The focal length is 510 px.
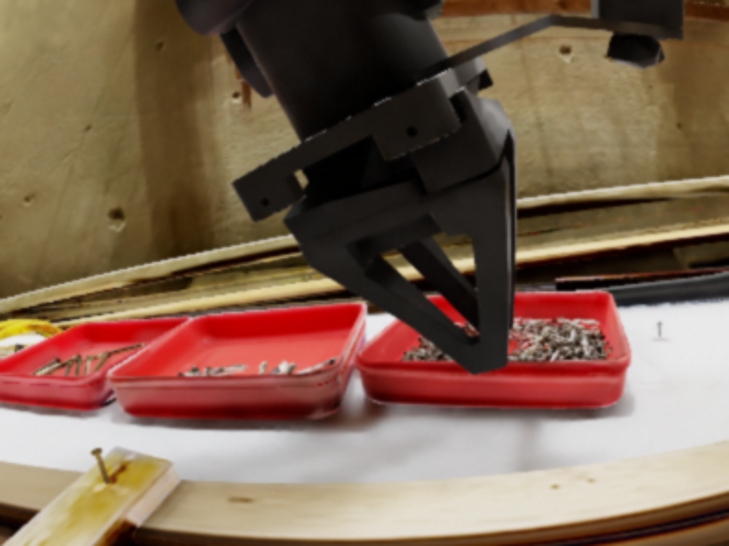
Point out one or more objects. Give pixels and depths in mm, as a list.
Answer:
- long wood slat [718,235]: 307 mm
- red tray [314,393]: 200 mm

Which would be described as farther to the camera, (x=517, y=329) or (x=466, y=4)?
(x=466, y=4)

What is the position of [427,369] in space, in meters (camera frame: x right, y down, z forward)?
(0.025, 0.039, 0.199)

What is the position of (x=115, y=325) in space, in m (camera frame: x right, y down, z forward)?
(-0.188, 0.038, 0.350)

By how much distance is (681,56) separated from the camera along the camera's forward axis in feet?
1.259

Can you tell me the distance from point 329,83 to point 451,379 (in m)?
0.122

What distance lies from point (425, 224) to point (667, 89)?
1.286 ft

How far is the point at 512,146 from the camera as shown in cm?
16.9

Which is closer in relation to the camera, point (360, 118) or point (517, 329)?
point (360, 118)

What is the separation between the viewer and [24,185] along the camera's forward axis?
19.79 inches

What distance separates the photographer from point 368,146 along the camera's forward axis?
18.3cm

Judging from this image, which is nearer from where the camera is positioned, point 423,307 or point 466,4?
point 423,307

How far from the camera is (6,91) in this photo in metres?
0.485

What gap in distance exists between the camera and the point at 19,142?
0.494 m

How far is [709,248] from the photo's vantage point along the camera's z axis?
38.4 cm

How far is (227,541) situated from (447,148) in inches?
4.12

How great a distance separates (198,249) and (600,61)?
42.2 cm

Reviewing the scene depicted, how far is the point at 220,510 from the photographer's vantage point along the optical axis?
10.0 centimetres
